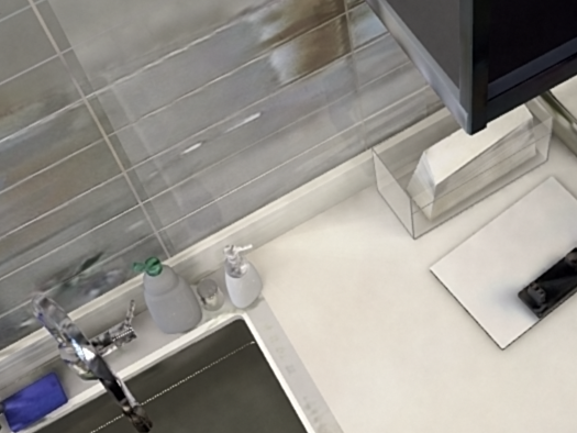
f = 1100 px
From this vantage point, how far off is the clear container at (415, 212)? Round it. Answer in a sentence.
I'd estimate 1.9 metres.
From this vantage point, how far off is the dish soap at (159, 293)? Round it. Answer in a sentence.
I'd estimate 1.9 metres.
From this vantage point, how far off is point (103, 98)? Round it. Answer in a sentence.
I'd estimate 1.5 metres.
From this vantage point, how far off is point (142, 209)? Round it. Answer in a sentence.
I'd estimate 1.8 metres.
